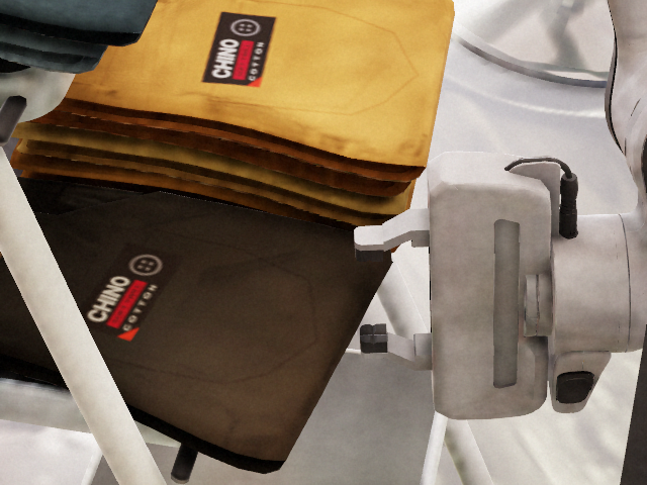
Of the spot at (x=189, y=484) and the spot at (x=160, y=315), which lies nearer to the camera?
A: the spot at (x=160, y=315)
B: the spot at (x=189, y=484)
A
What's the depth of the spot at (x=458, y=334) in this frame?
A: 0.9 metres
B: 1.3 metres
B
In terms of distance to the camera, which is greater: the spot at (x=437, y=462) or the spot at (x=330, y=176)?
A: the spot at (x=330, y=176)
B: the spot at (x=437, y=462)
B
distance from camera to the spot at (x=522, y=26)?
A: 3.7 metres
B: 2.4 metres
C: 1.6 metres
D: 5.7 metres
B
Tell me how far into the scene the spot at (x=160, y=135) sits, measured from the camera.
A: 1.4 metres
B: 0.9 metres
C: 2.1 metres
A
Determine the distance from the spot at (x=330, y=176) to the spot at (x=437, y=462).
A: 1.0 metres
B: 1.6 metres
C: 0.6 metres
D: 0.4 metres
D
